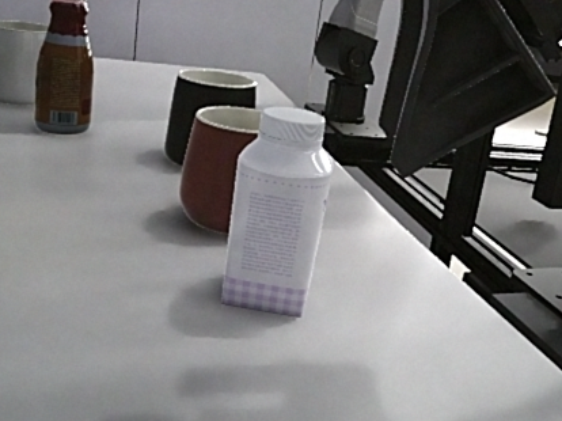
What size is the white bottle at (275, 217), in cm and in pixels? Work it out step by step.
Actual size ≈ 13.2 cm
Edges: (259, 310), (295, 108)
Size in the image = sqrt((295 - 259)^2 + (310 - 108)^2) = 205 px
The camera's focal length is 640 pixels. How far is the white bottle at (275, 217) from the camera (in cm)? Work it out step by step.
Distance from the camera = focal length * actual size / size in the image = 640 * 13.2 / 205 = 41.2 cm
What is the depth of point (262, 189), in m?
0.393
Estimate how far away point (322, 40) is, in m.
0.983
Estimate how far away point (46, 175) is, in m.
0.581
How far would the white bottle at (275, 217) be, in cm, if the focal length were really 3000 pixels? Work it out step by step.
Distance from the camera = focal length * actual size / size in the image = 3000 * 13.2 / 205 = 193.2 cm
